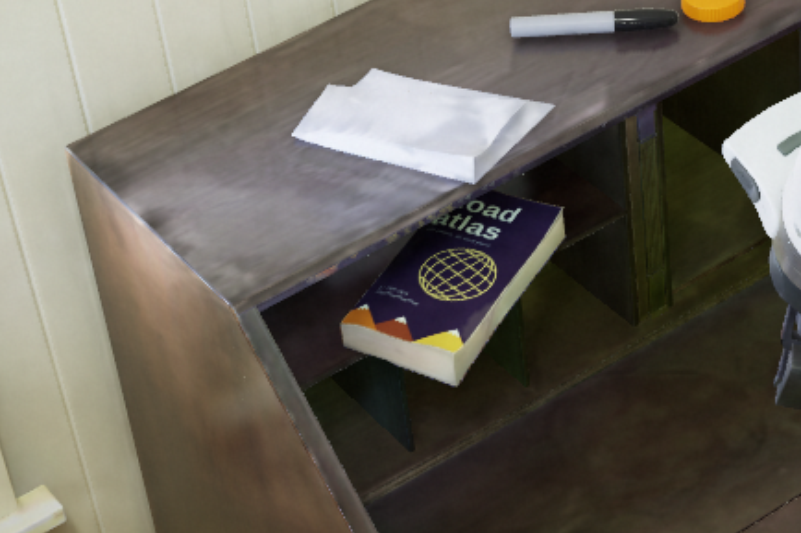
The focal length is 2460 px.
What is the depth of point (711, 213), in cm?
224.1
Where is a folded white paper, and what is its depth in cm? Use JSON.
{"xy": [406, 107], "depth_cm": 199.7}
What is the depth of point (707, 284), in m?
2.173
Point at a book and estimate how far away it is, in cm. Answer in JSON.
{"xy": [425, 288], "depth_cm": 196.3}
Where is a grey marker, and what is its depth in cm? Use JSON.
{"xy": [517, 23], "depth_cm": 205.1}
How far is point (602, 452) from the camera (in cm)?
203.2
